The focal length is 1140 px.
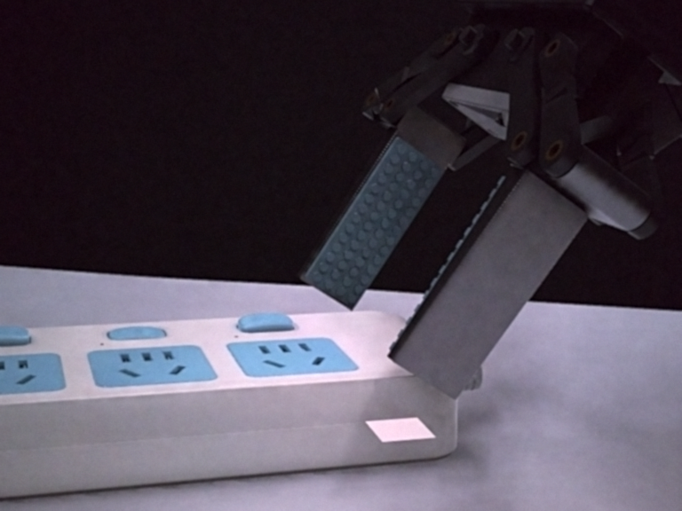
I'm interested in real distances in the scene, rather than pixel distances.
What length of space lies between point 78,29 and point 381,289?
53.4cm

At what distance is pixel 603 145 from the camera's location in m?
0.331

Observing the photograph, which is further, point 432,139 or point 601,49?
point 432,139

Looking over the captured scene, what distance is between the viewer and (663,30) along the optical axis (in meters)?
0.319

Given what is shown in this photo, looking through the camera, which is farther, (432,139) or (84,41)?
(84,41)

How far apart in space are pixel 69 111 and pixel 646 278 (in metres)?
0.793

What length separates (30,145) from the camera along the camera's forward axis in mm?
1594

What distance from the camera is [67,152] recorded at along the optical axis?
5.145ft

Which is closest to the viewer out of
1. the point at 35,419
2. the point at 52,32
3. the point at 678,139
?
the point at 35,419

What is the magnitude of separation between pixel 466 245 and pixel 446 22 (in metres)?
1.084

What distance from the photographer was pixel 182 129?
58.73 inches

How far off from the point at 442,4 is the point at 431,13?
0.021 metres

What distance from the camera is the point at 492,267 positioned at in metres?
0.311

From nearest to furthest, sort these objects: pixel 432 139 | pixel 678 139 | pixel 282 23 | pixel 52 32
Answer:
pixel 432 139
pixel 678 139
pixel 282 23
pixel 52 32

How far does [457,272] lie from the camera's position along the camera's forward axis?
1.014ft

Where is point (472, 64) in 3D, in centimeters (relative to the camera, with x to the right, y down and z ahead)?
(4.3, -6.3, 37.2)

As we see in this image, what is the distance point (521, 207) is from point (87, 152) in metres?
1.316

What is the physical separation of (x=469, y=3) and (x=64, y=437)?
7.76 inches

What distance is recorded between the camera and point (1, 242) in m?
1.656

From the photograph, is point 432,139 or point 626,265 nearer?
point 432,139

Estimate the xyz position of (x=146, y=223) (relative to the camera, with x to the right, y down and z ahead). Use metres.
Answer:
(-0.267, -0.044, 1.555)

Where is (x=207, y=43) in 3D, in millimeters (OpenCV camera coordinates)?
(-171, -272, 1452)

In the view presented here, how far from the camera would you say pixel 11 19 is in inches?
61.97
